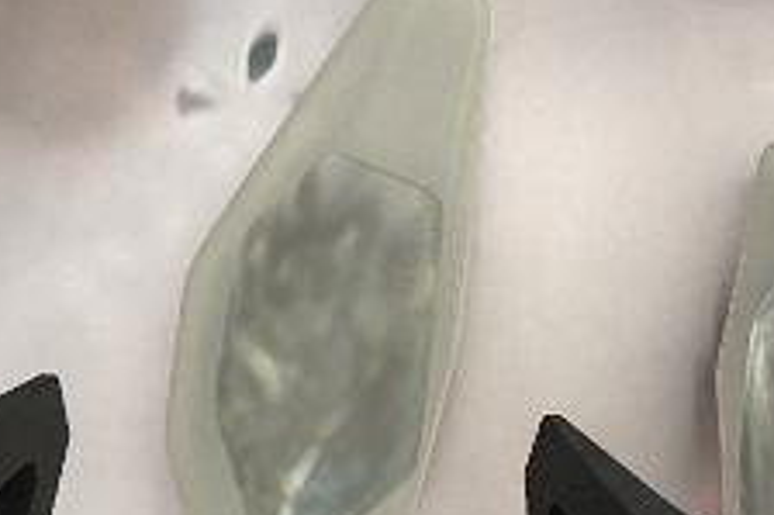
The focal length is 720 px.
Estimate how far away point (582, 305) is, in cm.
17.5
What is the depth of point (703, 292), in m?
0.175
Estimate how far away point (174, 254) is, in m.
0.175
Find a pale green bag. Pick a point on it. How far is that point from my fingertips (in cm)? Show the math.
Where the fingertips would meet: at (297, 428), depth ≈ 11.2 cm
Pale green bag: at (361, 336), depth ≈ 14.4 cm
Forward = object depth - fingertip depth = 14.4 - 11.2 = 3.2 cm
Right of the fingertips ≈ 1.1 cm
Down from the fingertips ≈ -1.1 cm
Straight-line distance = √(forward² + right² + down²) = √(3.2² + 1.1² + (-1.1)²) = 3.6 cm
